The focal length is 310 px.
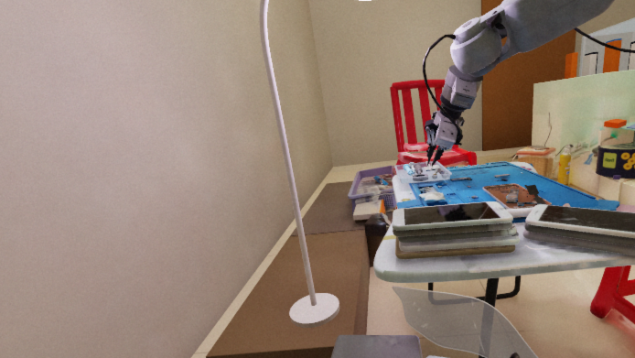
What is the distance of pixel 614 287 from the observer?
0.65m

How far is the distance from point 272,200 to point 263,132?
35.1 centimetres

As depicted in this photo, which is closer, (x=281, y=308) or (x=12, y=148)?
(x=12, y=148)

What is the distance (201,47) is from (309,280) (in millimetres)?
951

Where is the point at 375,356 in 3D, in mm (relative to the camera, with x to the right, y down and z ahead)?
(65, 191, 313)

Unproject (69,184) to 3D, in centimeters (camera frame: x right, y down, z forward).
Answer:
(-46.3, 1.9, 72.3)

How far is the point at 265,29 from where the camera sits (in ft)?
2.07

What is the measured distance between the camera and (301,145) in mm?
2377

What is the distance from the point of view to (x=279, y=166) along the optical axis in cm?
187.5

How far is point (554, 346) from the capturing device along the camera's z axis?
65.5 cm

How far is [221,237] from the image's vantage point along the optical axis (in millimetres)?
1205

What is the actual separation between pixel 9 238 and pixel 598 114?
218.3 centimetres

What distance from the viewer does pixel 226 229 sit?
124.2cm

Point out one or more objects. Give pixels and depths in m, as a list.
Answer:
- phone screen (473,210): 0.397 m
- red plastic chair (408,109): 1.551 m

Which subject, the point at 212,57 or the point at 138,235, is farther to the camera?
the point at 212,57

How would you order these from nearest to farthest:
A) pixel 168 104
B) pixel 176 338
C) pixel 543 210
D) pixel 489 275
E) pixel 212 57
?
pixel 489 275 < pixel 543 210 < pixel 176 338 < pixel 168 104 < pixel 212 57

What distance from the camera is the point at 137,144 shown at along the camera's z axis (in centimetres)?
90.3

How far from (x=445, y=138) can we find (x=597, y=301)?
2.159 feet
